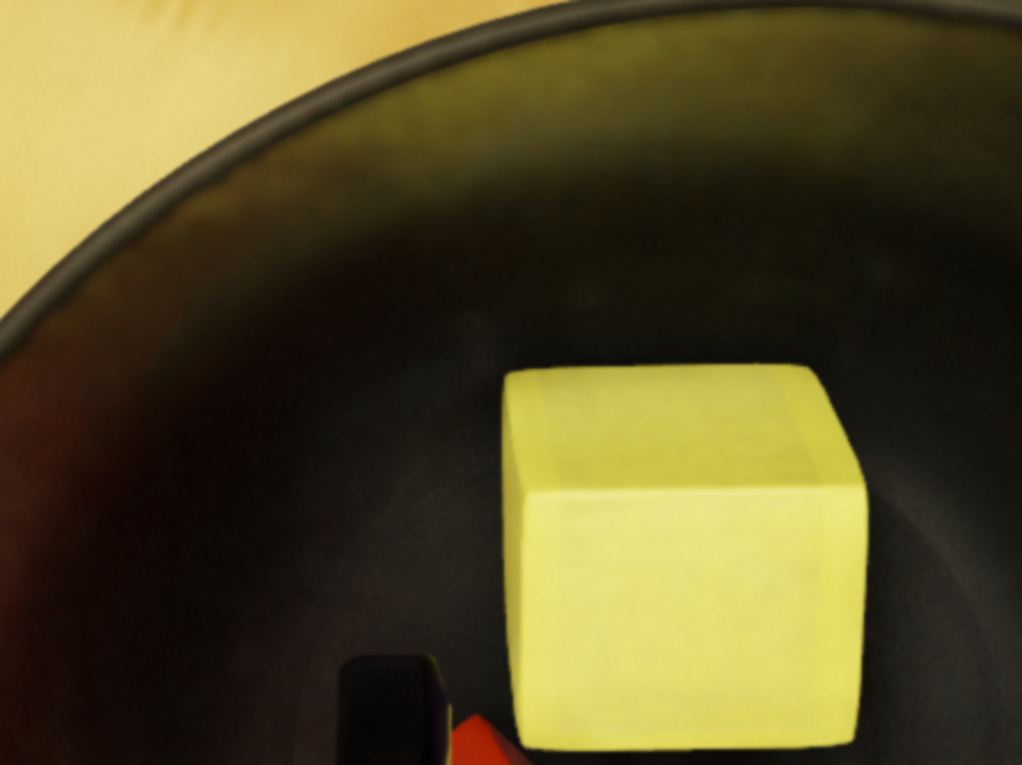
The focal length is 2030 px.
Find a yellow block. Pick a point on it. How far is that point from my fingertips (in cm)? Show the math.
Where the fingertips would meet: at (761, 736), depth: about 16.7 cm
Yellow block: at (672, 564), depth: about 19.8 cm
Ahead = object depth - fingertip depth = 19.8 - 16.7 = 3.1 cm
Right of the fingertips: about -0.2 cm
Down from the fingertips: about -1.3 cm
Total distance = sqrt(ahead^2 + right^2 + down^2) = sqrt(3.1^2 + (-0.2)^2 + (-1.3)^2) = 3.4 cm
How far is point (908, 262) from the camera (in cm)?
21.1
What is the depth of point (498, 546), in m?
0.227
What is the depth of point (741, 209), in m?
0.209
